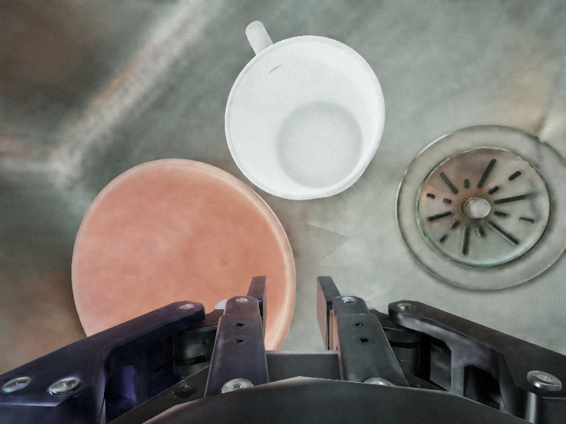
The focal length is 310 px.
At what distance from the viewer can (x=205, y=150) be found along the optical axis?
10.26 inches

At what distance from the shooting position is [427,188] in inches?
9.20

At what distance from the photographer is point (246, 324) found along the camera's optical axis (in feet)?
0.272

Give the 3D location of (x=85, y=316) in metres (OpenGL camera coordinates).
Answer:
(-0.130, -0.069, -0.206)

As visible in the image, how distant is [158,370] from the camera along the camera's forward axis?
0.098 m

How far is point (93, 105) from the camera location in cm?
25.8

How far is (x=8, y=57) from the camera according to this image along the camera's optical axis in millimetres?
190

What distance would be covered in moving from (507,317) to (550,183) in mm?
97

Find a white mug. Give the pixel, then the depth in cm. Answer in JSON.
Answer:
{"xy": [286, 129], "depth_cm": 23.7}

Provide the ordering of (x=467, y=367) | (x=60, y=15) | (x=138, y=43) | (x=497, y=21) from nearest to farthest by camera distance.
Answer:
(x=467, y=367)
(x=60, y=15)
(x=497, y=21)
(x=138, y=43)

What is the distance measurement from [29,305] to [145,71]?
0.191 metres

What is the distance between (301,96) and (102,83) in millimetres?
162

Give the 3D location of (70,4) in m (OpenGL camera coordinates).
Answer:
(-0.129, 0.126, -0.189)

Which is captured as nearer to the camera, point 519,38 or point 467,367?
point 467,367

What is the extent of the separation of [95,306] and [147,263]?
0.048 m

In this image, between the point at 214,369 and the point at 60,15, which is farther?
the point at 60,15

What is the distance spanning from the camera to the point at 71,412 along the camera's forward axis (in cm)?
5.9

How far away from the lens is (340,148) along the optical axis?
0.755 ft

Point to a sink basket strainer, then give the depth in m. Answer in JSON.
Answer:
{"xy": [495, 226], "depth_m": 0.234}
